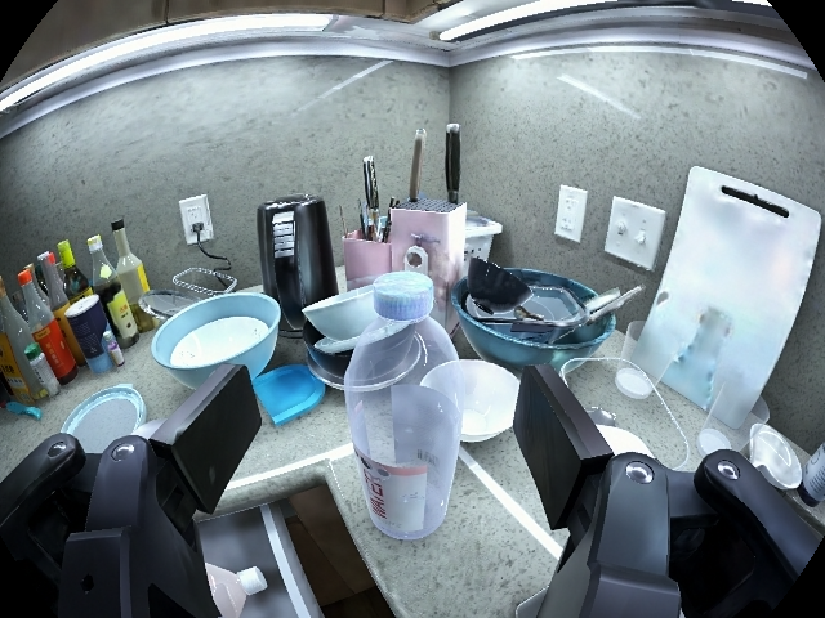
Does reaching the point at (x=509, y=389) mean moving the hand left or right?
right

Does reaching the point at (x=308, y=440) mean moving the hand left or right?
left

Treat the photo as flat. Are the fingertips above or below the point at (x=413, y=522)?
above

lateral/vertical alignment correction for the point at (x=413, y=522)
right: 0.9 cm, down: 19.7 cm

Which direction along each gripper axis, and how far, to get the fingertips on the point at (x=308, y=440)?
left: 12.2 cm, down: 22.7 cm, forward: 21.7 cm

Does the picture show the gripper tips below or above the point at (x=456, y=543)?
above

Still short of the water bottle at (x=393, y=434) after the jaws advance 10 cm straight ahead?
no

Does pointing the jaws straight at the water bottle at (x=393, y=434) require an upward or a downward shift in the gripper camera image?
down

